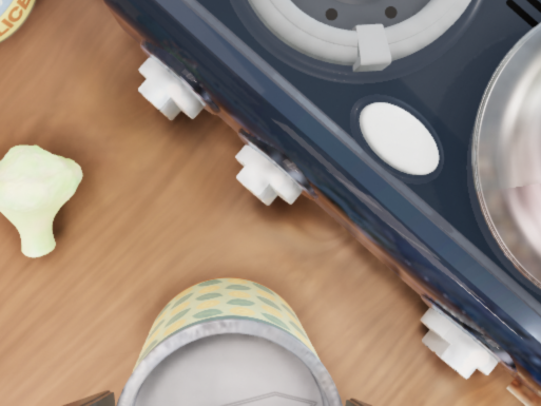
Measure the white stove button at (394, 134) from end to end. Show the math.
Actual span ≈ 2.9 cm
Opposite edges: (366, 106), (431, 171)
Span in the image = √((431 − 366)² + (171 − 106)²) = 92 px
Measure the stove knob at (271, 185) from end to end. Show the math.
Actual span ≈ 2.6 cm
Opposite edges: (235, 156), (292, 203)
Span in the image = √((292 − 235)² + (203 − 156)²) = 74 px
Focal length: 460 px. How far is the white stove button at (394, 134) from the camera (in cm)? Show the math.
Depth = focal length × actual span ÷ span in the image = 460 × 2.9 ÷ 92 = 14.5 cm
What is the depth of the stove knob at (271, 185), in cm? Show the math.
Depth = focal length × actual span ÷ span in the image = 460 × 2.6 ÷ 74 = 16.2 cm
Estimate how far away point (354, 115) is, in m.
0.148
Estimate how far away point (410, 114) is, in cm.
14.5
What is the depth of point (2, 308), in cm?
18.4
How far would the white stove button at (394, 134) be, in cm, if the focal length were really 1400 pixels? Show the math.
Depth = focal length × actual span ÷ span in the image = 1400 × 2.9 ÷ 92 = 44.1 cm
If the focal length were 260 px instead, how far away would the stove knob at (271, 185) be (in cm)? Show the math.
Depth = focal length × actual span ÷ span in the image = 260 × 2.6 ÷ 74 = 9.1 cm
